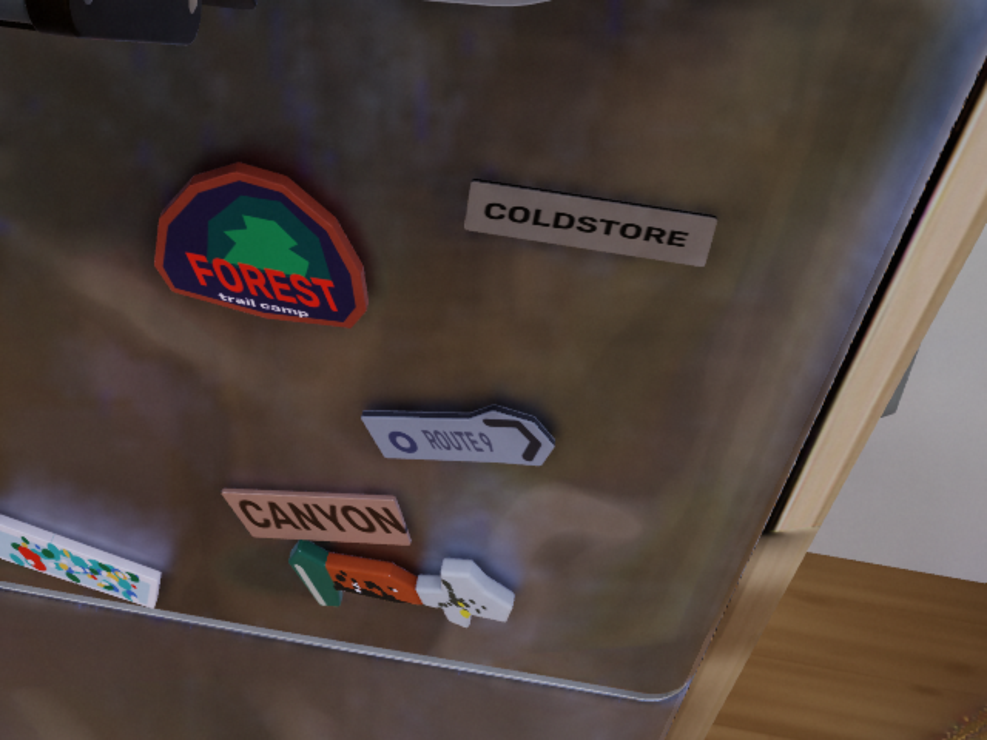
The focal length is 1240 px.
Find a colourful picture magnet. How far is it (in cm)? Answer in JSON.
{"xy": [26, 544], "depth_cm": 66.0}
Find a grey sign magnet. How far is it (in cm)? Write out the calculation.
Pixel: (485, 427)
Edges: (367, 427), (552, 436)
Span in the image = √((552 - 367)² + (436 - 427)²) = 185 px
Physical span ≈ 7.7 cm
Depth = focal length · physical span / span in the image = 1240 · 7.7 / 185 = 51.6 cm
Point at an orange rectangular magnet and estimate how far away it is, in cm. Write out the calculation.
Pixel: (321, 515)
Edges: (234, 511), (403, 520)
Span in the image = √((403 - 234)² + (520 - 511)²) = 169 px
Physical span ≈ 8.5 cm
Depth = focal length · physical span / span in the image = 1240 · 8.5 / 169 = 62.4 cm
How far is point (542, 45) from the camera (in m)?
0.35
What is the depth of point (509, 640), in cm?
67.5
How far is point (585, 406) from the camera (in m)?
0.49
